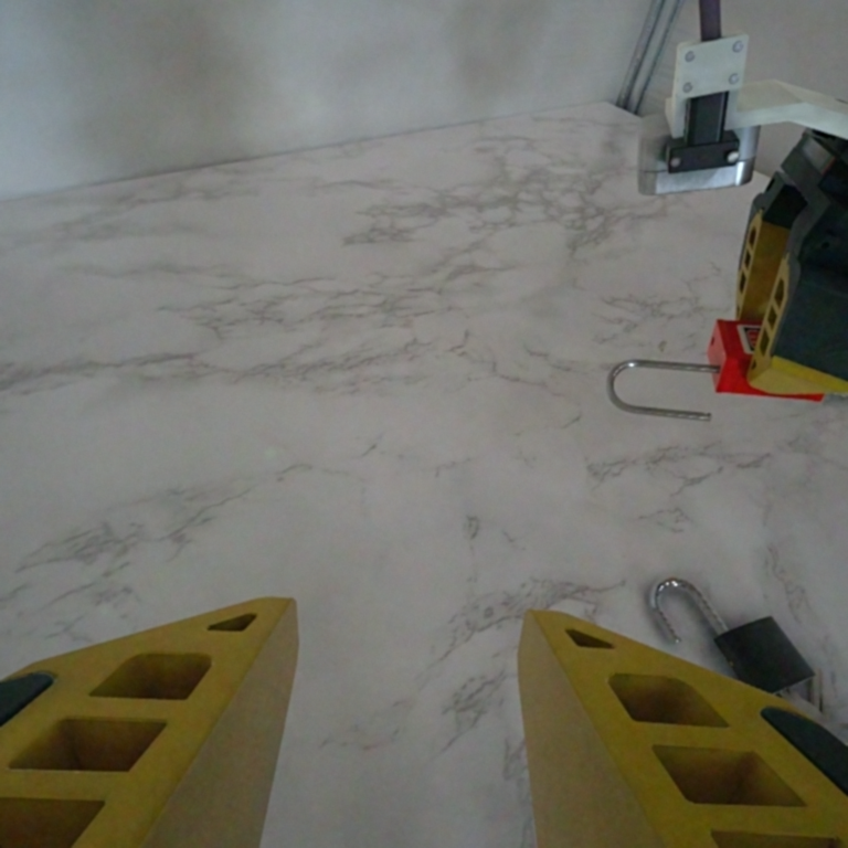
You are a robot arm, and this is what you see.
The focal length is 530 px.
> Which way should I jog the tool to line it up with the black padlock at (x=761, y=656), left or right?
Right.
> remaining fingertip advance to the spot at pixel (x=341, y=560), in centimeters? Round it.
13 cm or so.
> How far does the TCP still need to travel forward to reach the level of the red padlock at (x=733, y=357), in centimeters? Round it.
Around 17 cm to go.
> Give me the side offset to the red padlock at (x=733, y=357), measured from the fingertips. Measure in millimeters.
Probably 144 mm to the right.
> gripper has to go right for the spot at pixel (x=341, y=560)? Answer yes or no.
no
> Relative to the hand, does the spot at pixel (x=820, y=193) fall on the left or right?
Right, as far as I can tell.
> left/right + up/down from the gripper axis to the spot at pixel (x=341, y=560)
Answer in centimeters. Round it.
You'd move 4 cm to the left and 9 cm down.
